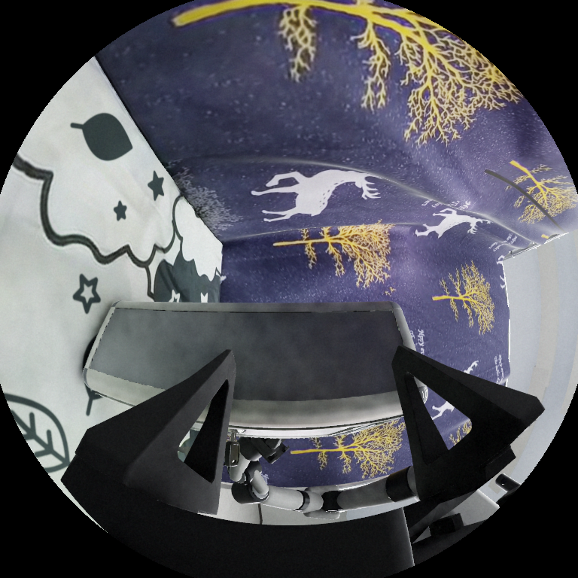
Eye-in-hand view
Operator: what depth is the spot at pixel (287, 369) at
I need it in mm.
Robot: 126 millimeters.
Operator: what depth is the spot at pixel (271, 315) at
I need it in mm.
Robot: 154 millimeters.
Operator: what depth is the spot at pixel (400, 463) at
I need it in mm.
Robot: 453 millimeters.
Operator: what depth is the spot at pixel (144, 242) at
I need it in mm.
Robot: 222 millimeters.
